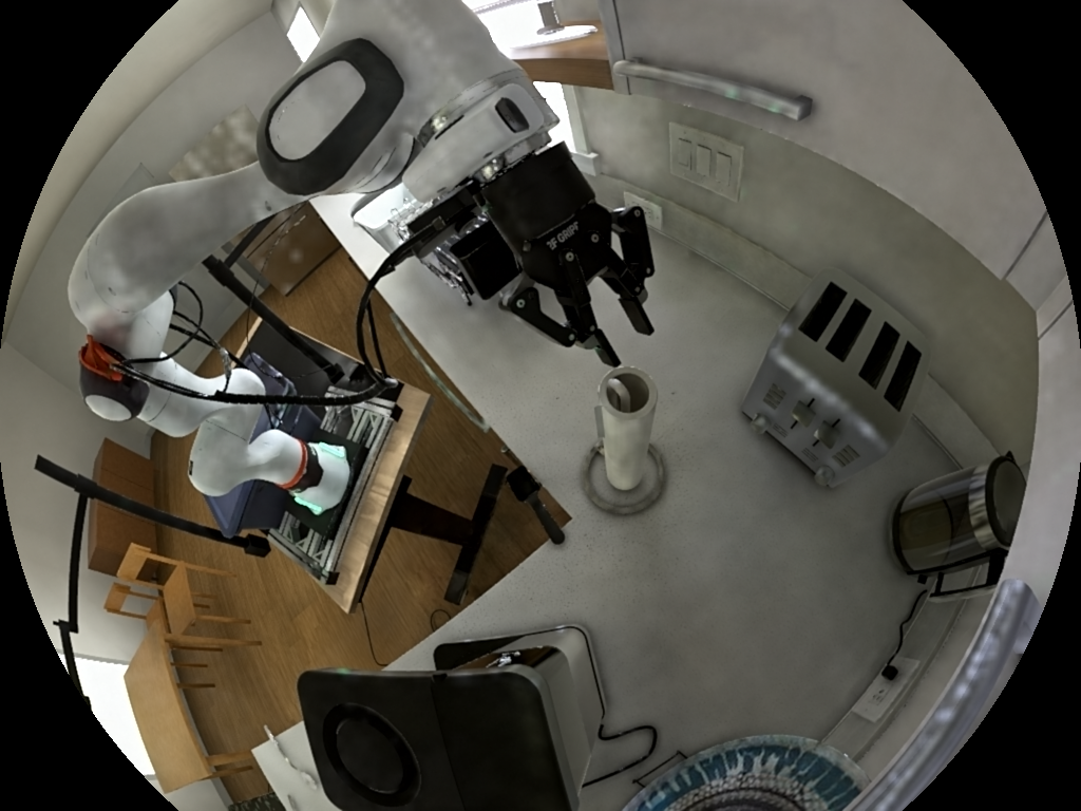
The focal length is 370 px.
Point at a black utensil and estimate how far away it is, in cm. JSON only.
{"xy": [524, 483], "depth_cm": 65.0}
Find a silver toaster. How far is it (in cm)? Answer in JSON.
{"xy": [851, 358], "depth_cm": 39.6}
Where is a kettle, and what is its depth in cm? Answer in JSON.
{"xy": [937, 527], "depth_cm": 30.4}
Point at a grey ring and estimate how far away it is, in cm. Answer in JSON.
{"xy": [591, 453], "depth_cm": 63.9}
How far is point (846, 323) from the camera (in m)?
0.483
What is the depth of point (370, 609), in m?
1.497
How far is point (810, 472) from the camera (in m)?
0.531
